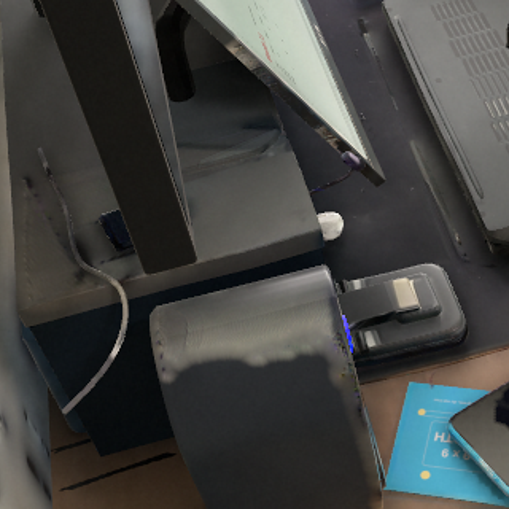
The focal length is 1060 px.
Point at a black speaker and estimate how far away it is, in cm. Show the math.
Location: (250, 414)
Opposite edges: (173, 431), (359, 384)
Apparent size = sqrt((359 - 173)**2 + (431 - 384)**2) = 192 px
True size ~ 11.0 cm
Distance = focal length * true size / apparent size = 1060 * 11.0 / 192 = 60.7 cm
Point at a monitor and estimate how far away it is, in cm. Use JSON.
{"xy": [296, 70], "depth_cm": 78.1}
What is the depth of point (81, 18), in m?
0.409
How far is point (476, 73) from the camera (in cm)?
98.0
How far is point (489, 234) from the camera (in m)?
0.845
